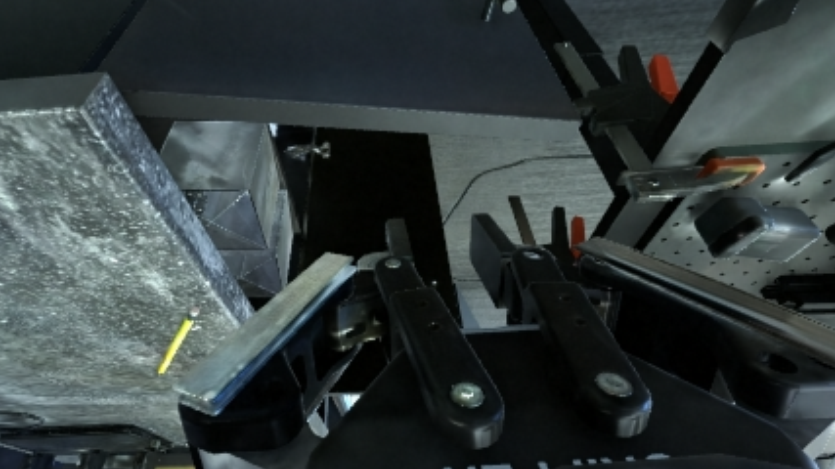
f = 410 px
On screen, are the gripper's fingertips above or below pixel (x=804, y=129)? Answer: Below
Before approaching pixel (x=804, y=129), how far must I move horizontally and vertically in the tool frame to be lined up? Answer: 32.1 centimetres right and 1.4 centimetres up
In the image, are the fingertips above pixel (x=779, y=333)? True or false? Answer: True
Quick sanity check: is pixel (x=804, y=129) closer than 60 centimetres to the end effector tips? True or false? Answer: True
